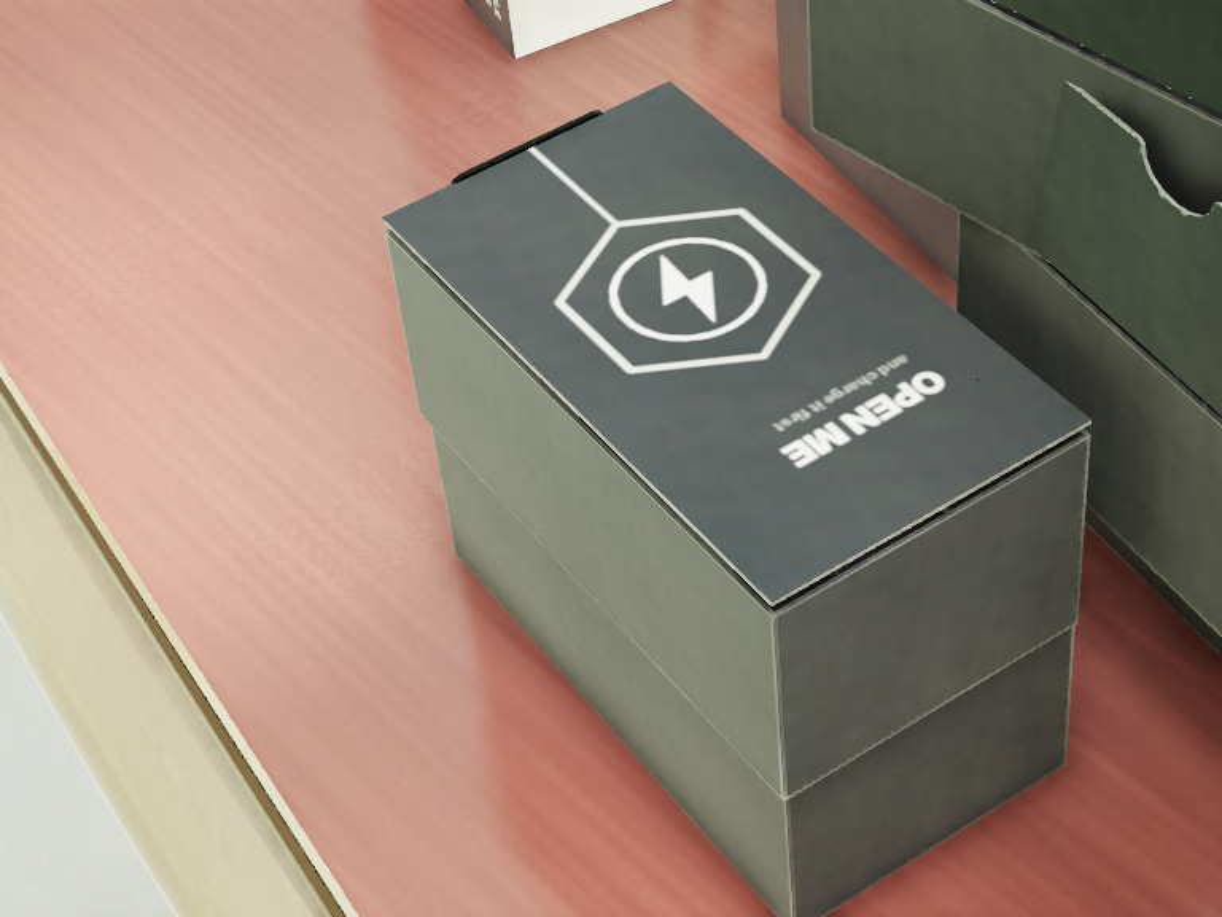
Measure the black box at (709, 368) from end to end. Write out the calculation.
Actual span: about 19.3 cm
Edges: (506, 151), (996, 673)
Span in pixels = sqrt((996 - 506)^2 + (673 - 151)^2) = 716 px
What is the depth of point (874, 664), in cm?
60.2
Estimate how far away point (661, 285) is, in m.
0.644
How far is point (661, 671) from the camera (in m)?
0.663
